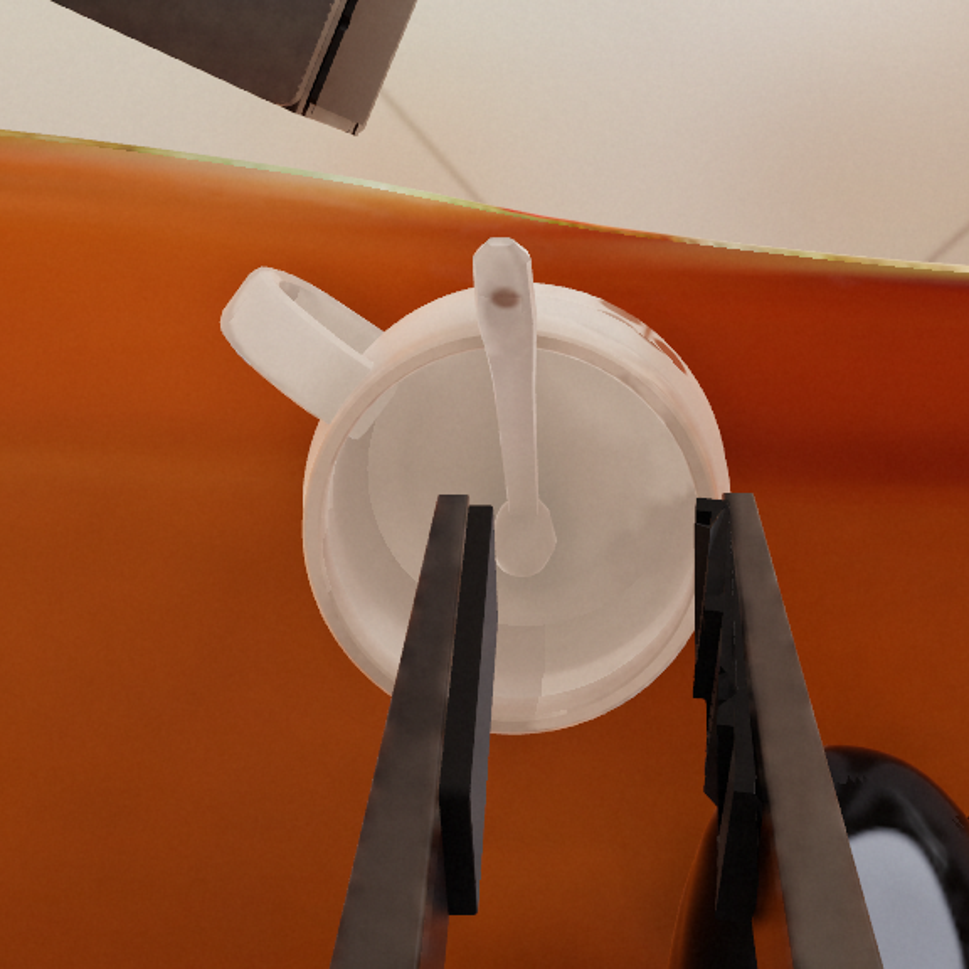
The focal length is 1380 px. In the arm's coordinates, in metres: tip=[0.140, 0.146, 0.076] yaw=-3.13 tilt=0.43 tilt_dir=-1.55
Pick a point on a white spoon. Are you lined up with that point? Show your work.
White spoon: pixel (510, 349)
Where the gripper would land: (588, 404)
Error right in the image ≈ -0.014 m
Error up in the image ≈ 0.021 m
Image right, in the arm's axes = (cos(yaw), sin(yaw)) = (cos(-3.13), sin(-3.13)) = (-1.000, -0.012)
Image up, in the arm's axes = (-sin(yaw), cos(yaw)) = (0.012, -1.000)
Move = error right · image right + error up · image up = -0.014 · (-1.000, -0.012) + 0.021 · (0.012, -1.000) = (0.014, -0.021) m
New position = tip + move = (0.140, 0.146) + (0.014, -0.021) = (0.154, 0.125) m
Distance to move = √(0.014² + (-0.021)²) = 0.025 m
Lined up (within 0.02 m)? 0.025 ≥ 0.02, so no
